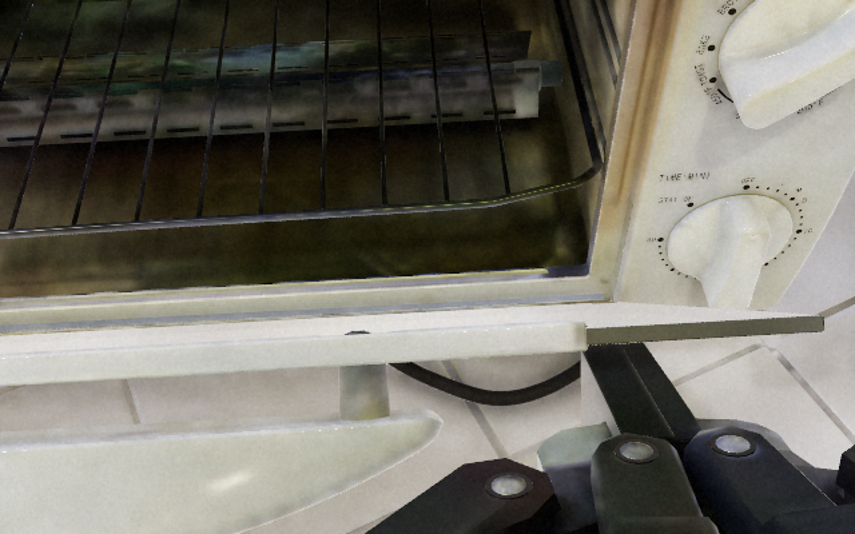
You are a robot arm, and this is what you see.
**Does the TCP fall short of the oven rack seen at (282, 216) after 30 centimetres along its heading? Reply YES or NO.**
NO

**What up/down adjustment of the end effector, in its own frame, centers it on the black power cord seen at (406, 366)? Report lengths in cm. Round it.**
6 centimetres down

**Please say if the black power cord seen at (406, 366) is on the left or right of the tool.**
Left

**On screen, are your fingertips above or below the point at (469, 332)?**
Below

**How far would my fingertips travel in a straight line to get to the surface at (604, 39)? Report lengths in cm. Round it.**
16 centimetres

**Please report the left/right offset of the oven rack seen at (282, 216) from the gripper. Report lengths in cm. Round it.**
8 centimetres to the left

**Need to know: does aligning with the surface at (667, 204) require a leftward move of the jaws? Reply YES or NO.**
NO

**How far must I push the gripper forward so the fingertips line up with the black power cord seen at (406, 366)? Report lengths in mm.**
158 millimetres

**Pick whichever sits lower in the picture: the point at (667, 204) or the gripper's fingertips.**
The gripper's fingertips

